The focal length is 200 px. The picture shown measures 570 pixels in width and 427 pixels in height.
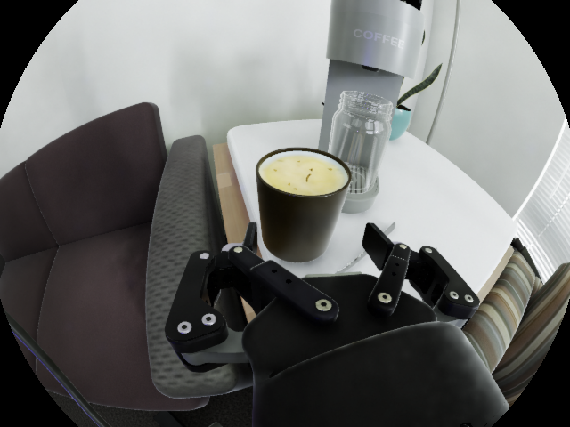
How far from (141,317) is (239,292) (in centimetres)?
44.7

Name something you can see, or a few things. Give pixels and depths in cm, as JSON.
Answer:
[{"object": "clear glass jar", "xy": [357, 150], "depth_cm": 22.5}, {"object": "plant", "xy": [402, 111], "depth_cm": 42.2}, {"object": "coffee maker drip tray", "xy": [367, 204], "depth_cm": 27.5}, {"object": "dark brown tapered cup", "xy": [301, 207], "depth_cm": 16.0}]

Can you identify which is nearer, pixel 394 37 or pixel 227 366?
pixel 394 37

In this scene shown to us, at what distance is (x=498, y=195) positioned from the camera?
21.48 inches

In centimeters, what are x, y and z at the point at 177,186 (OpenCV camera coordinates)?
(-24.3, -6.2, 41.8)

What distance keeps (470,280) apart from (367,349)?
1.002 ft

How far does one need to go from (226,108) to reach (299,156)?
0.590 m

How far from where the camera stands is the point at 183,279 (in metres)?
0.082

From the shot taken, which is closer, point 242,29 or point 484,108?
point 242,29

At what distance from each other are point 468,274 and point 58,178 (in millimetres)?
1034

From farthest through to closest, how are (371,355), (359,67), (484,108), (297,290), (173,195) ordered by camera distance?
(484,108)
(173,195)
(359,67)
(297,290)
(371,355)

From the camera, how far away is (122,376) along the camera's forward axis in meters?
0.242

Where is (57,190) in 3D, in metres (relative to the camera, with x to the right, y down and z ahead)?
(-0.759, -0.076, 0.374)

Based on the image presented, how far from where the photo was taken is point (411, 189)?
1.124 ft

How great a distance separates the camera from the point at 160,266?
276mm

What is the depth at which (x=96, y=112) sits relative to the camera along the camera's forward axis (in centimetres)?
44.4

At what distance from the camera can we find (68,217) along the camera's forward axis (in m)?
0.427

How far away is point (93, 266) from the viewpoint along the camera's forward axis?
1.374ft
